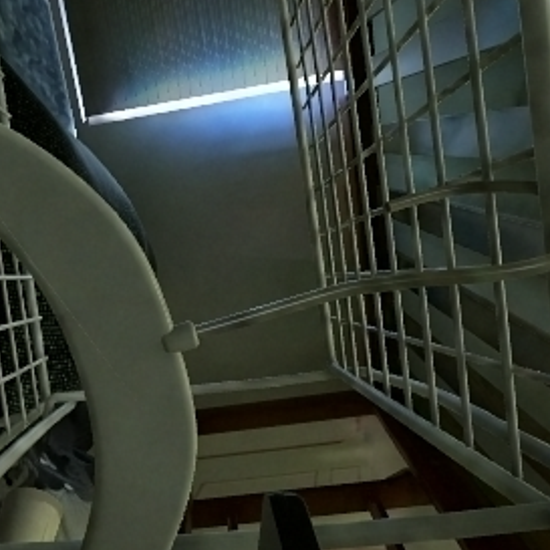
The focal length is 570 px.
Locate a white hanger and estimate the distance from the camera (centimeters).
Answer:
[61, 232], 10.5 centimeters

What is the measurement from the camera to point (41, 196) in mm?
103

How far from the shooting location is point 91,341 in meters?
0.11

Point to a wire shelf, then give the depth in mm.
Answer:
(546, 83), 133 mm

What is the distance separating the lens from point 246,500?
1.24 m

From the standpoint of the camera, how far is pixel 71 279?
10.6cm

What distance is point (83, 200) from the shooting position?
0.344 feet

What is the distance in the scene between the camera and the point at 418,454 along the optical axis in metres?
1.26

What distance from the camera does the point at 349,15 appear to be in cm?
133.6
